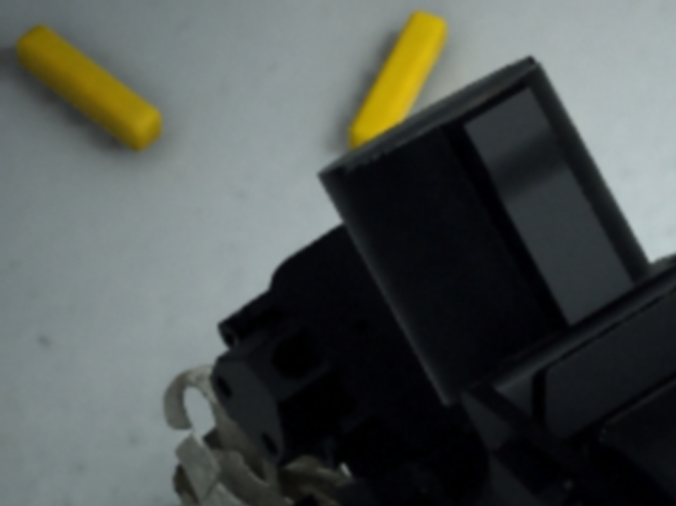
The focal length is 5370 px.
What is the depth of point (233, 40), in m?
1.650
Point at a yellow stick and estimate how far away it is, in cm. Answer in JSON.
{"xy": [91, 83], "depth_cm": 162.1}
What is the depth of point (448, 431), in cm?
127.4
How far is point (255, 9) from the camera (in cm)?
165.7
